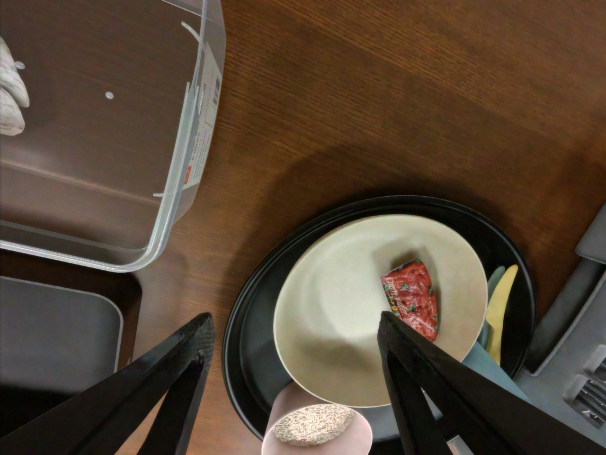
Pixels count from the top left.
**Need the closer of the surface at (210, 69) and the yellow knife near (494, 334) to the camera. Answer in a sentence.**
Between the surface at (210, 69) and the yellow knife near (494, 334), the one that comes first in depth is the surface at (210, 69).

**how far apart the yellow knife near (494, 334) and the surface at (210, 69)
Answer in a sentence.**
Going straight from the yellow knife near (494, 334) to the surface at (210, 69) covers 38.5 cm.

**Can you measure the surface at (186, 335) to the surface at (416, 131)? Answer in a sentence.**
As the crow flies, the surface at (186, 335) to the surface at (416, 131) is 24.5 cm.

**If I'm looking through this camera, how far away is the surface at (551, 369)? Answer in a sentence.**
The distance from the camera to the surface at (551, 369) is 26.7 cm.

